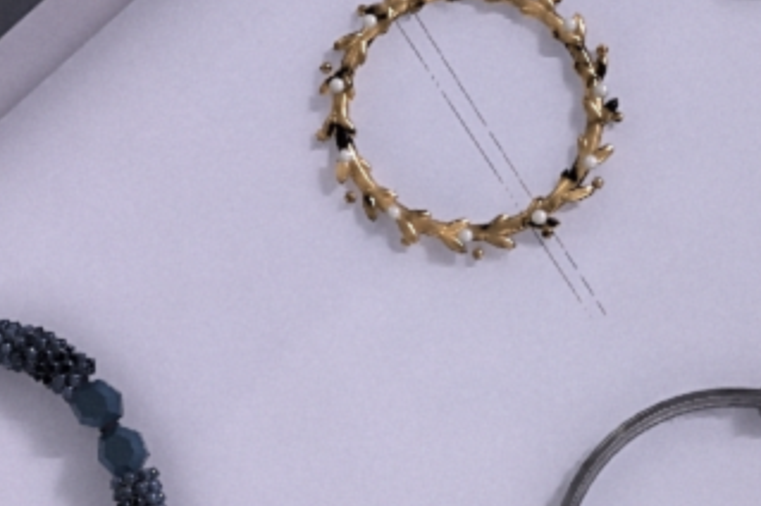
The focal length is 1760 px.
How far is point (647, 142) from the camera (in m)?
0.265
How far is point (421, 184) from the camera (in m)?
0.267
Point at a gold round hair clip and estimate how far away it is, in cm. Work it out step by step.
Position in the image: (499, 232)
Edges: (327, 118), (617, 101)
Span in pixels = sqrt((617 - 327)**2 + (118 - 101)**2) = 290 px
Physical span ~ 4.4 cm
Distance = focal length * physical span / span in pixels = 1760 * 4.4 / 290 = 26.7 cm
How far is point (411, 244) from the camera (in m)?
0.265
